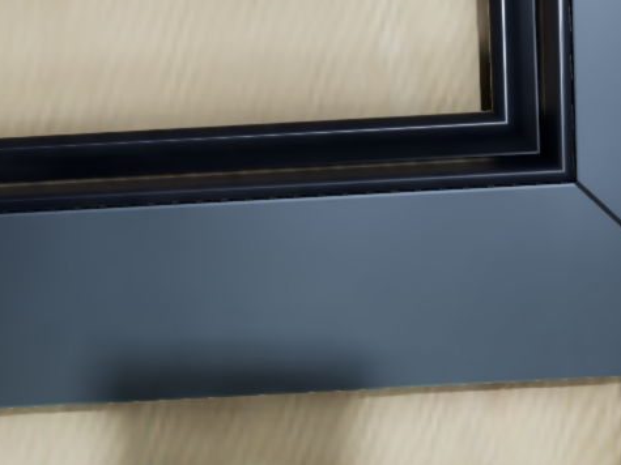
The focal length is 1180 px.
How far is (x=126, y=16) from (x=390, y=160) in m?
0.033

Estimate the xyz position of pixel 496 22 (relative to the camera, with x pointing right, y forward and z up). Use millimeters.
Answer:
(19, 121, 22)

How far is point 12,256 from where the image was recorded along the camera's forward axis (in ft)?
0.395

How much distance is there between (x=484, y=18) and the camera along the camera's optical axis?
0.128 metres

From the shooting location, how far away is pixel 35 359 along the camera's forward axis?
12.2 centimetres

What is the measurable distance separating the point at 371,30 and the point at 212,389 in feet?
0.140

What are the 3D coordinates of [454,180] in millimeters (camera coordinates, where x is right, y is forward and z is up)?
(14, 118, 5)

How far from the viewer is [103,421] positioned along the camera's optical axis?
0.447 feet

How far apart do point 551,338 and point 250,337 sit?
3.1cm

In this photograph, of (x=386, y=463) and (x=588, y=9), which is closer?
(x=588, y=9)

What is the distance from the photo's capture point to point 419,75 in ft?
0.425

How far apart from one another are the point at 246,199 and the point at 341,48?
22mm

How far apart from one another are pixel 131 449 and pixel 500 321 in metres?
0.046

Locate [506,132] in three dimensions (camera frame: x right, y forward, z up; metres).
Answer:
(0.021, 0.123, 0.010)

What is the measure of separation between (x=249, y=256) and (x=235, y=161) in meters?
0.011

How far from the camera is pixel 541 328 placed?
0.393 feet

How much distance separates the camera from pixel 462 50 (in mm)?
129

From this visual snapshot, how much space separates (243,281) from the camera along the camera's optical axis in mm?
120

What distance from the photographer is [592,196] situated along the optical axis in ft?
0.386
